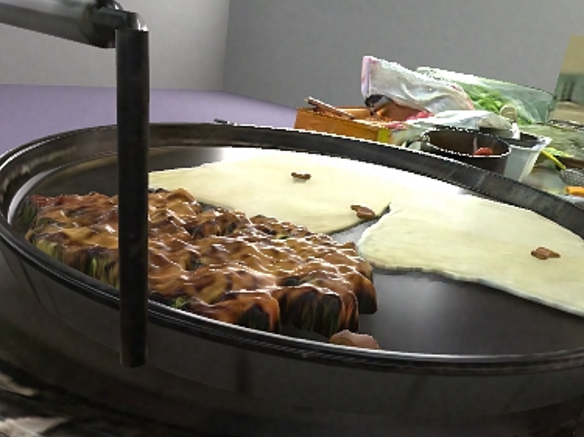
point-to-point distance the point at (235, 232)–the black round griddle at (497, 350) (inches) = 7.6
point-to-point distance the point at (47, 360)–the pale flatbread at (505, 251) (inches) = 14.3
point-to-point distance the point at (161, 262)–the point at (161, 227) (inches) = 2.2
point-to-point distance the point at (413, 156)–the point at (242, 164) (inches) = 10.7
the black round griddle at (497, 350) vs the point at (497, 184) farther = point at (497, 184)
